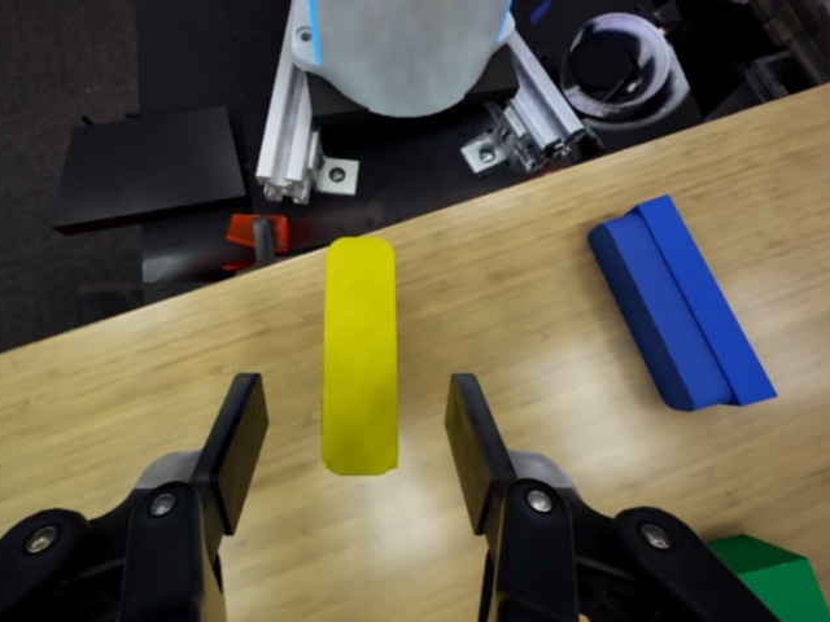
Q1. Compute the up-down displacement of the black rectangular slab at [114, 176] from the gripper's pointing axis in the end effector's frame. Use millimeters. Use signs: + is down.
A1. -32

Q2. lateral delta fingertips to point [809, 411]
Use millimeters. Positive means left.
A2. -283

Q3. From the tips of the fingers, how far forward along the approach axis is the black rectangular slab? Use millimeters.
A3. 260

Q4. Looking at the gripper, is the round ring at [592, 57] off to its left or its right?
A4. right

Q5. What left-right shift would put the TCP in line with the black rectangular slab? Use millimeters. Use signs: + is left.
A5. 231

Q6. Point [274, 483]: lateral and vertical shift needed to align the TCP? Use millimeters. Use signs: + is left and down.
A6. [52, 115]

Q7. From the end effector's own viewpoint, up or down to point at the round ring?
A7. up

Q8. Is the gripper to the left of point [265, 46] in the image? True or false?
A8. False.

